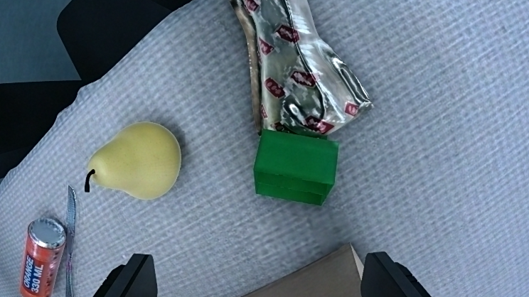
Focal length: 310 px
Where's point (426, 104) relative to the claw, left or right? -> Right.
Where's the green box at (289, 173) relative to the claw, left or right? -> Right.
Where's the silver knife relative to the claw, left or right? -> Left.
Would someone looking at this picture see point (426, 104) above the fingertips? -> Yes.
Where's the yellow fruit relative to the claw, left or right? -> Left.
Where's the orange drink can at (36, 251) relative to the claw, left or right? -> Left.
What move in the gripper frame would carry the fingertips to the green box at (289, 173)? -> Right 2.6 cm, up 1.1 cm, forward 11.8 cm.
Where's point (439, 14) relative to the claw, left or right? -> Right.
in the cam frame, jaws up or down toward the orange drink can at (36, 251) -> Down.
